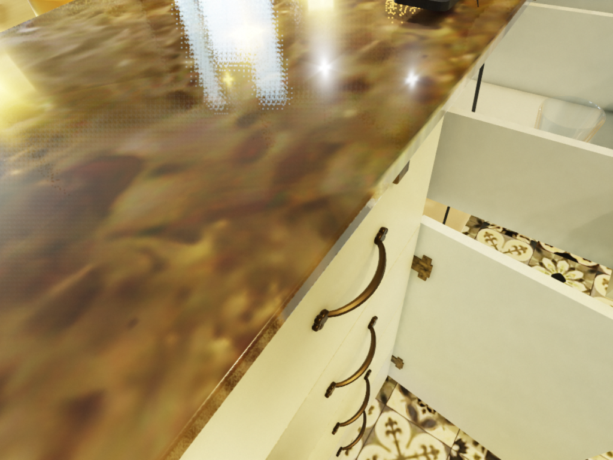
camera distance the surface at x=120, y=51 minus the surface at x=354, y=173 - 18.5 cm
the surface at x=34, y=449 depth value - 19.8 cm
the surface at x=354, y=173 to the surface at x=331, y=403 straight line - 38.9 cm
the surface at x=577, y=170 camera depth - 40.5 cm
nearer of the surface at x=208, y=181 and the surface at x=331, y=403 - the surface at x=208, y=181
the surface at x=39, y=29 depth from viewpoint - 56.5 cm
